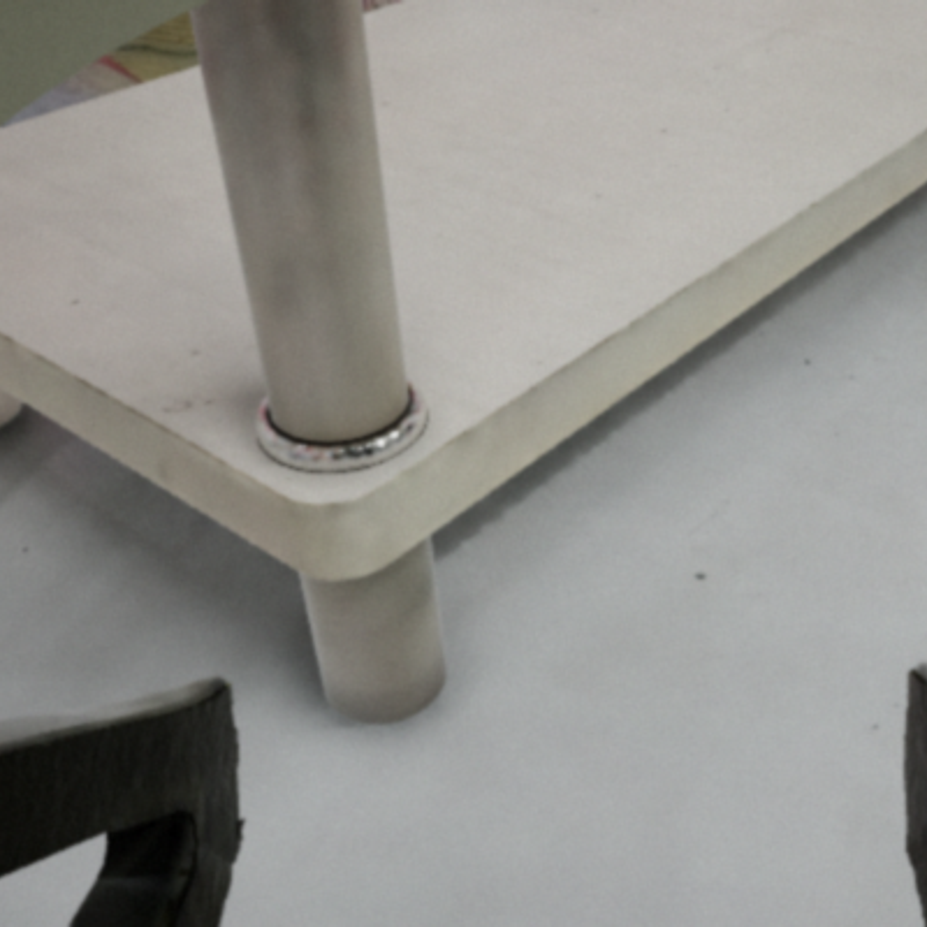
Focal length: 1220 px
[request] Along the approach vector, what's the offset from the TCP to the spot at (608, 466) (centimeters)? Round it. Answer in JSON.
[reply] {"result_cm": 20}
